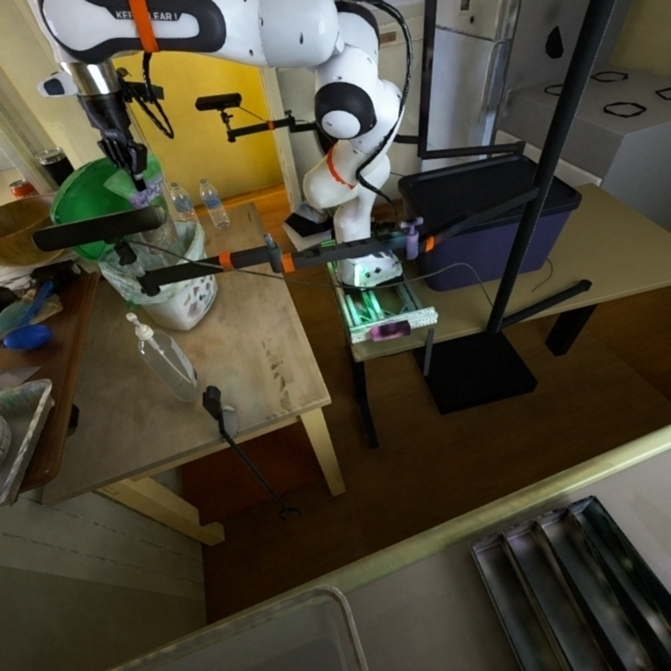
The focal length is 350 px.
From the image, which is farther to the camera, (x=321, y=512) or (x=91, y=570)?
(x=321, y=512)

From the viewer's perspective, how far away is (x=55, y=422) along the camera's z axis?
26.05 inches

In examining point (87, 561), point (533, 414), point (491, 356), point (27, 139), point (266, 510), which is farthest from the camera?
point (491, 356)

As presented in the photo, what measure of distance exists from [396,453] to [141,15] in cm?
159.8

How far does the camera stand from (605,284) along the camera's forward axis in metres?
1.108

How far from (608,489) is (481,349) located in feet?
4.051

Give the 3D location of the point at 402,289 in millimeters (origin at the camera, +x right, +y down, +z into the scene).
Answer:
(221, -151, 1143)

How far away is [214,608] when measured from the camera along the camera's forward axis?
51.52 inches

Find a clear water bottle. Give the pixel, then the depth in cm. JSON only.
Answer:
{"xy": [184, 204], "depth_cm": 127.4}

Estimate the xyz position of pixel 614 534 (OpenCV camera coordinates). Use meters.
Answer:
(0.449, 0.320, 0.557)

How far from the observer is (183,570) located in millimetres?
1243

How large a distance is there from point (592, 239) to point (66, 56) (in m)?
1.544

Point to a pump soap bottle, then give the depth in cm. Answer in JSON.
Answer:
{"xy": [156, 350], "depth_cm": 71.6}

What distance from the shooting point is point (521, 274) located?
118.2cm

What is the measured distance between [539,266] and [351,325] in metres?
0.680

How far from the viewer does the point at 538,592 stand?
54.7 cm

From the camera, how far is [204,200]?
1.263 meters

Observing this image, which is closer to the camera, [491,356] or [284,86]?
[491,356]

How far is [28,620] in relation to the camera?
2.125 feet
